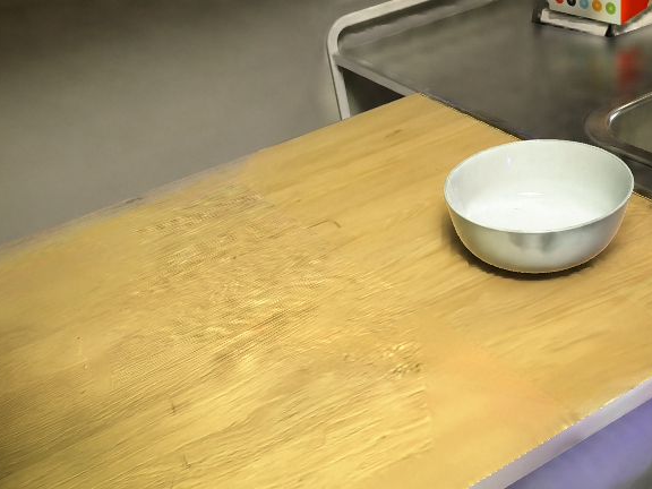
### What distance is the spot at pixel [204, 425] from the camera at (millimetres)? Spell it out.
five hundred twelve millimetres

### Please compute the straight-line distance between the bowl at [499, 221] and the spot at pixel [204, 425]. (Unit: millimetres) Spell it out.
three hundred sixty-four millimetres

### Please identify which of the bowl at [499, 221] and the spot at pixel [119, 431] is nearest the camera.
the spot at pixel [119, 431]

### For this image, determine the depth of the spot at pixel [552, 154]. (Unit: millimetres) Spell it out.
six hundred fifty-one millimetres

### Find the distance between the spot at pixel [512, 242] and the camera. (Unit: millimetres) Spell it out.
five hundred thirty-six millimetres

### Please determine how far apart the spot at pixel [119, 431] and the spot at pixel [552, 154] are. (Unit: millimetres) Spell it out.
five hundred eight millimetres

### What's the depth of the spot at pixel [522, 309] in this frame (millimetres)? Spell it out.
five hundred forty-six millimetres

### Estimate the distance from the camera to the spot at pixel [631, 290]. (Unit: millimetres) Spell it out.
five hundred thirty-seven millimetres

